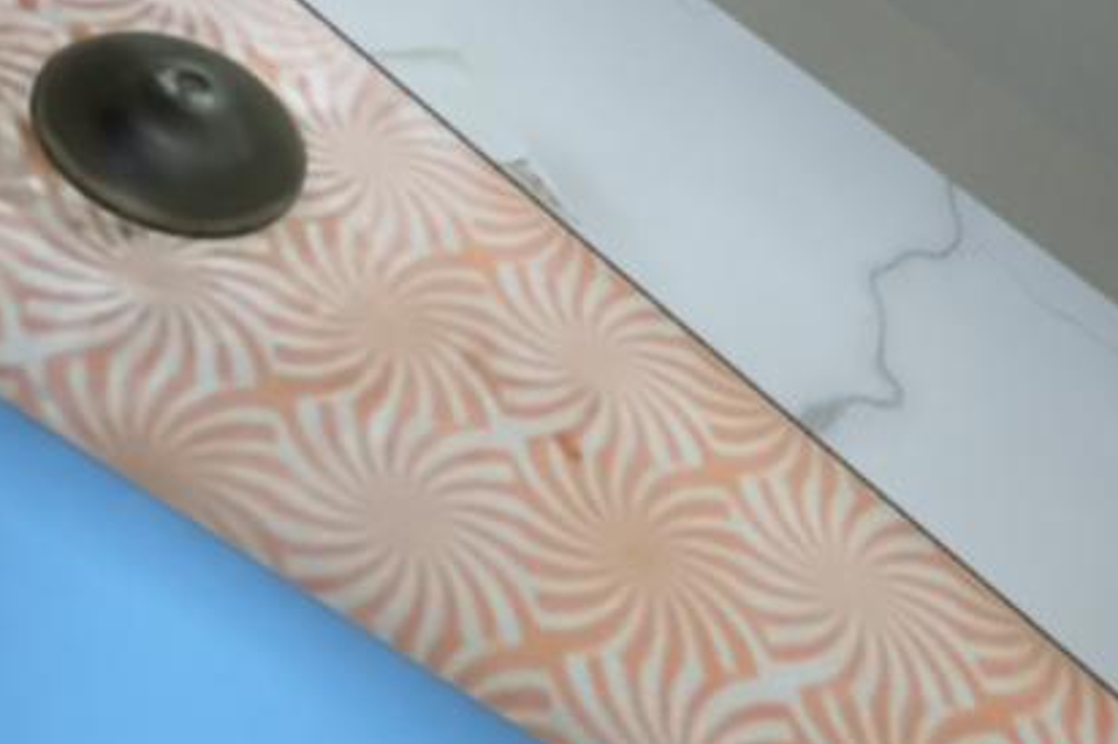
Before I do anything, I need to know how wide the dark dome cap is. My estimate is 30 millimetres.
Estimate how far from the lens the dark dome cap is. It's 181 millimetres away.
